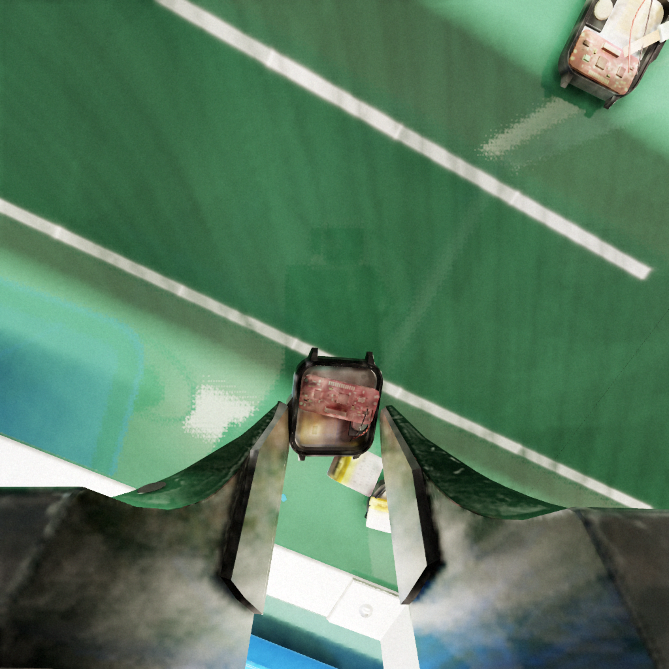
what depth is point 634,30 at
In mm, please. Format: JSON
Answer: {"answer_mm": 152}
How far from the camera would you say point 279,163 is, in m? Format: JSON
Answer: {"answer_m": 0.171}
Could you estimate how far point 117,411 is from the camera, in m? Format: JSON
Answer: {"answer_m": 0.205}
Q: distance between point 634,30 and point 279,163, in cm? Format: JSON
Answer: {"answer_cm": 16.8}
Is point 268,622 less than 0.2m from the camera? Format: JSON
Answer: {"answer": false}
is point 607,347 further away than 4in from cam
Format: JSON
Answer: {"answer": true}
